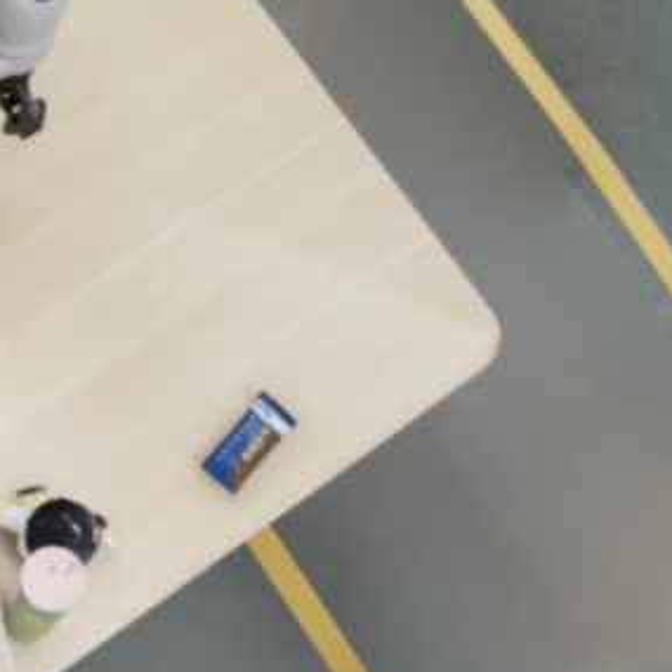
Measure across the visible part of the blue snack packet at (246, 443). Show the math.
True span ≈ 11.8 cm
Edges: (215, 480), (279, 405)
Span in the image = √((279 - 215)² + (480 - 405)²) = 99 px
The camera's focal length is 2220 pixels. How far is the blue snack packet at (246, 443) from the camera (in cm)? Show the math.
Depth = focal length · true span / span in the image = 2220 · 11.8 / 99 = 264.6 cm
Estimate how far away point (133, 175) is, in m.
2.675
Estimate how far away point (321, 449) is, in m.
2.633
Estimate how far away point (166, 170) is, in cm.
268.3
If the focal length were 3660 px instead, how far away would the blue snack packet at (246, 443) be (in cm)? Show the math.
Depth = focal length · true span / span in the image = 3660 · 11.8 / 99 = 436.2 cm
